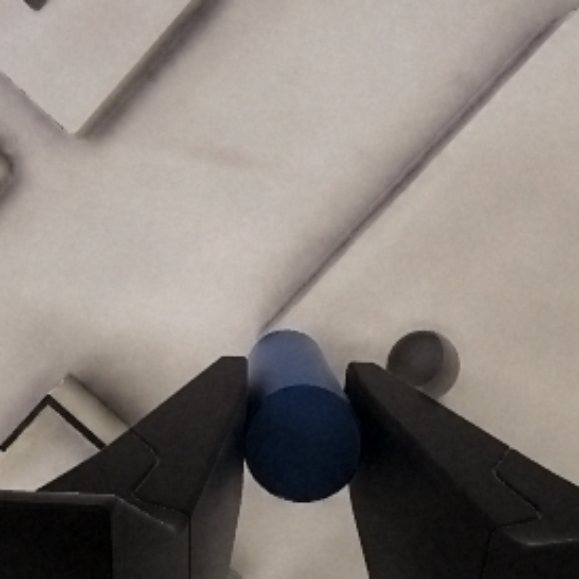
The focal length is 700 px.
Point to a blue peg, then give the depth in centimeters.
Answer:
(323, 446), 9.1 centimeters

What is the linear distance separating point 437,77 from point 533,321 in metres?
0.06

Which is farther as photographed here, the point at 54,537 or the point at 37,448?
the point at 37,448

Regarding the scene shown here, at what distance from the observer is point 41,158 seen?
16.7 centimetres

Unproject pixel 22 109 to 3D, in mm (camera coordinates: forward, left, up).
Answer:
(166, 66, 44)

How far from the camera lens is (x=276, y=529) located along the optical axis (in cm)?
18.0

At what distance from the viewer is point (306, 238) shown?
173 millimetres

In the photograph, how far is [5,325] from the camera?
17.0cm

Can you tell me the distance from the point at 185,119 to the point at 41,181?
39mm

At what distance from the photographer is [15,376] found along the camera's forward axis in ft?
0.56

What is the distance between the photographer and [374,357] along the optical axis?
0.537ft

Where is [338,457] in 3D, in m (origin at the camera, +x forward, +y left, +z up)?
(0.091, -0.006, -0.022)

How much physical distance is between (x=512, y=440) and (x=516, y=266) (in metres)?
0.04

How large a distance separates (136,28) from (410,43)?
65 millimetres

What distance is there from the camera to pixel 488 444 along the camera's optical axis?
0.08 meters

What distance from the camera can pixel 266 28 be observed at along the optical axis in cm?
16.8
